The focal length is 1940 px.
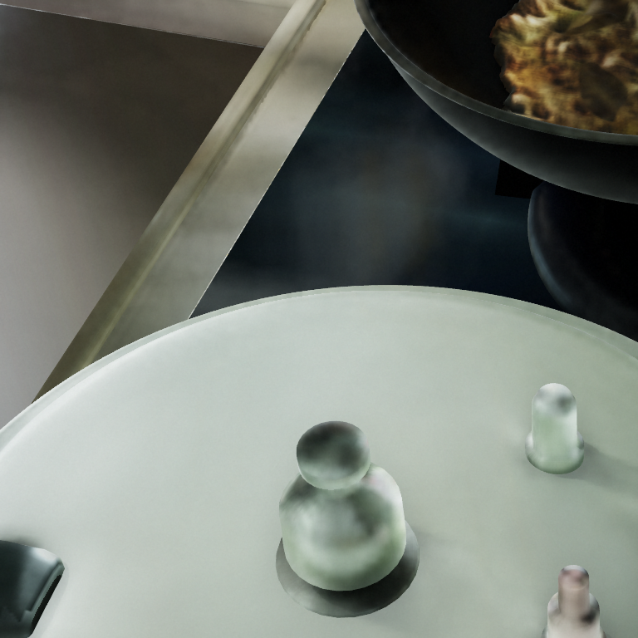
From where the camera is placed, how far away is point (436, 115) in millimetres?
1067

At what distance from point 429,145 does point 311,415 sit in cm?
52.5

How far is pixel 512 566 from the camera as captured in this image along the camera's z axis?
1.627 ft

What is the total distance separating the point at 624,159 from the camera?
0.797m

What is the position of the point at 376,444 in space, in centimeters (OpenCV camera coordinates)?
(1.6, 3.4, 53.0)

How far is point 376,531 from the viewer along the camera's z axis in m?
0.476

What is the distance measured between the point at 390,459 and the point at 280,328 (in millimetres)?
73

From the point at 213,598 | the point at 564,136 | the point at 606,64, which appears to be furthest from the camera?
the point at 606,64

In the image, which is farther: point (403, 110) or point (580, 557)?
point (403, 110)

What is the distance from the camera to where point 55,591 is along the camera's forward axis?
20.15 inches

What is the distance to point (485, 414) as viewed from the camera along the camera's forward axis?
1.764ft

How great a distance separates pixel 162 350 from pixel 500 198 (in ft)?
1.501

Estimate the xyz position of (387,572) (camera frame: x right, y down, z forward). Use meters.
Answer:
(0.017, 0.064, 0.486)

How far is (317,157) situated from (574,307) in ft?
0.612

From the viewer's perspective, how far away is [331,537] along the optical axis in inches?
18.68

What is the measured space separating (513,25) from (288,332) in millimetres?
452

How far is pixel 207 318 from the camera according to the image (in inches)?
24.29

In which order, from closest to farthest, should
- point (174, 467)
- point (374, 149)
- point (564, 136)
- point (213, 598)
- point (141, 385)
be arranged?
point (213, 598) → point (174, 467) → point (141, 385) → point (564, 136) → point (374, 149)

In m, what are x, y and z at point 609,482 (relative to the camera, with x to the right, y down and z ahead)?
(0.078, 0.044, 0.519)

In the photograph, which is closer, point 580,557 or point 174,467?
point 580,557

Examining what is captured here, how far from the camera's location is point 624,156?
79.5cm

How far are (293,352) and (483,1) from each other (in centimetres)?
47.0

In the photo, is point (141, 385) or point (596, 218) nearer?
point (141, 385)
